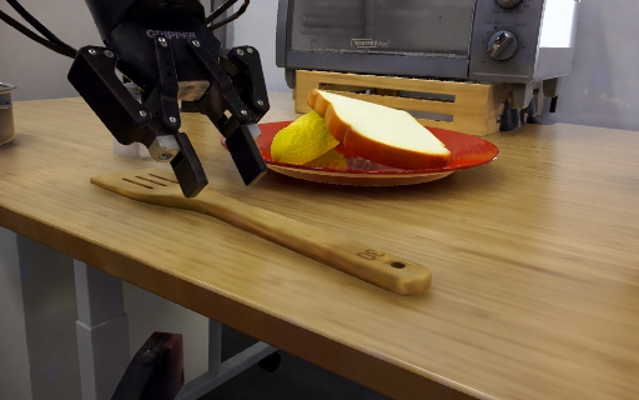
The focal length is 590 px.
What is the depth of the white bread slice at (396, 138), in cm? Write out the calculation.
True size ≈ 11.3 cm
Endpoints: (325, 121), (450, 152)
Apparent size = sqrt((450 - 325)^2 + (152 - 121)^2) = 129 px
Distance from the camera = focal length * true size / apparent size = 590 * 11.3 / 129 = 51.7 cm
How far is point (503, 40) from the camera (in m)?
0.692
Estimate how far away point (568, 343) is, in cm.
24.7
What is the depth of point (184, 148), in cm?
36.5
